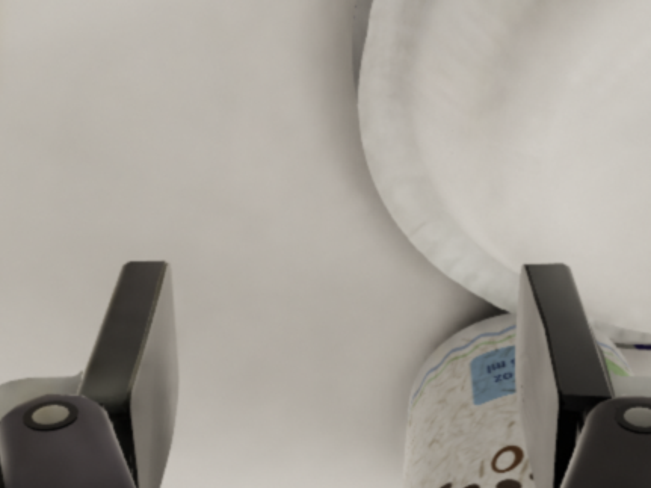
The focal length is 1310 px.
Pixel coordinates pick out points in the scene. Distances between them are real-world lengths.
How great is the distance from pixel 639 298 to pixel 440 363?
61 millimetres

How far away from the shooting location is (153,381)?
166 millimetres

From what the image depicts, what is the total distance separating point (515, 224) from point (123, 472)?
0.157 m

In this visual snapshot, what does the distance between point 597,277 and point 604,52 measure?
52mm

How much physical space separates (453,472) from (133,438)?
0.460 ft

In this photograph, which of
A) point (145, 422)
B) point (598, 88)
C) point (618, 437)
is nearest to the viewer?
point (618, 437)

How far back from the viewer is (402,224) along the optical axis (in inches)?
12.26

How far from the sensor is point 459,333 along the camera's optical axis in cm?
32.9

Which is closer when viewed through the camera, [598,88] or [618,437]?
[618,437]

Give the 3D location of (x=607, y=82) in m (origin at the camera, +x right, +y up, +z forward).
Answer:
(0.056, 0.032, 0.257)

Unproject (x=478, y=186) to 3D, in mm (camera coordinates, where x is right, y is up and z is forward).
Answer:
(32, 12, 275)

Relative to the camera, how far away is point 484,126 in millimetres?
266

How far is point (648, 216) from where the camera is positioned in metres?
0.273

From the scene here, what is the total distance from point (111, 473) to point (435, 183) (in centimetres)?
17.8

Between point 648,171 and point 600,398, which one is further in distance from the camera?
point 648,171

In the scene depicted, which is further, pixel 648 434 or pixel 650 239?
pixel 650 239

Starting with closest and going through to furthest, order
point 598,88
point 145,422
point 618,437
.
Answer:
point 618,437 → point 145,422 → point 598,88

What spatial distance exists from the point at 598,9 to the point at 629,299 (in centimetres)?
6.7

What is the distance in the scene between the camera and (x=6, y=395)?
0.155 meters

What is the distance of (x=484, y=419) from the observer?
0.289m

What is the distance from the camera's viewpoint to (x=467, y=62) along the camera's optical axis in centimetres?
26.8

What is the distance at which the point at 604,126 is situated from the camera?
262mm

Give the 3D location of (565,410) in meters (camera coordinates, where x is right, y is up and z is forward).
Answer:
(0.027, -0.019, 0.148)
